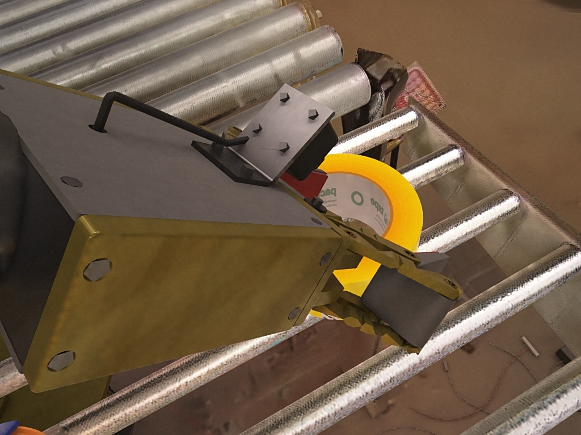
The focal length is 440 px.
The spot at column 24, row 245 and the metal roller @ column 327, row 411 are 0.25 m apart.
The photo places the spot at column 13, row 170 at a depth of 0.09 m.
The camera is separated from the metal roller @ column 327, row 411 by 0.30 m.
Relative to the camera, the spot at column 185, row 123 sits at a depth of 0.15 m.
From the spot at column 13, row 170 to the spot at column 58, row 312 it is 0.03 m.
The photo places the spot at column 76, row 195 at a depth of 0.09 m.
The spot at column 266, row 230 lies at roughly 0.12 m from the camera.
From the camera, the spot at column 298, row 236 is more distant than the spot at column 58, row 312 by 0.04 m.
